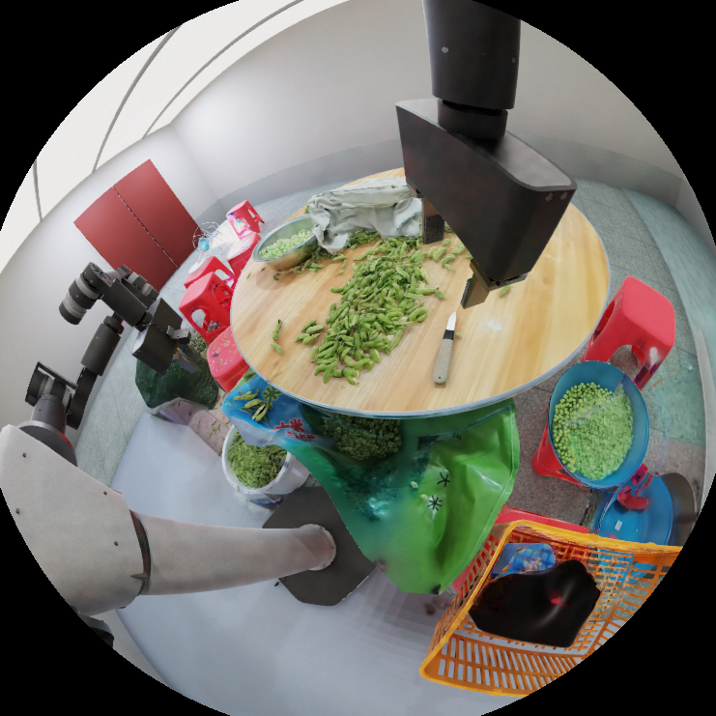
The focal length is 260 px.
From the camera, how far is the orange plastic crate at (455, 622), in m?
0.226
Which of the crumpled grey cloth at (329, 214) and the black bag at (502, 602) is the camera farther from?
crumpled grey cloth
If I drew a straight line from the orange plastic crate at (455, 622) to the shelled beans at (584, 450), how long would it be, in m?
0.644
